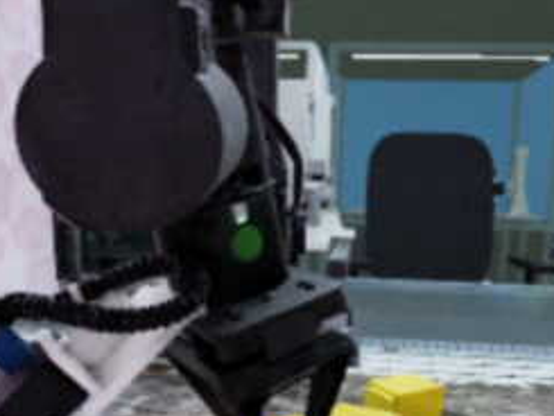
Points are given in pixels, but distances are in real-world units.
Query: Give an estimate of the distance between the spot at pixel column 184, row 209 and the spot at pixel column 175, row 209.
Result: The Euclidean distance from the spot at pixel column 184, row 209 to the spot at pixel column 175, row 209 measures 0.3 cm.
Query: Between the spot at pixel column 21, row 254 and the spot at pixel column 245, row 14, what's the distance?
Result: Measured in 3D, the distance from the spot at pixel column 21, row 254 to the spot at pixel column 245, row 14 is 61.6 cm.
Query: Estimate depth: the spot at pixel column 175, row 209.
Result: In this image, the depth of the spot at pixel column 175, row 209 is roughly 17.9 cm.
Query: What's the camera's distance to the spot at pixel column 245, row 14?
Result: From where the picture was taken, the spot at pixel column 245, row 14 is about 24.1 cm away.
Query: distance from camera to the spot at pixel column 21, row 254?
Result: Looking through the camera, the spot at pixel column 21, row 254 is about 75.9 cm away.
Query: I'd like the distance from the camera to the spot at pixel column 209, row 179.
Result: From the lens, the spot at pixel column 209, row 179 is about 17.7 cm away.
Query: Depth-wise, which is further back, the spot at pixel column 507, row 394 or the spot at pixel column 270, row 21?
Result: Of the spot at pixel column 507, row 394 and the spot at pixel column 270, row 21, the one farther from the camera is the spot at pixel column 507, row 394.
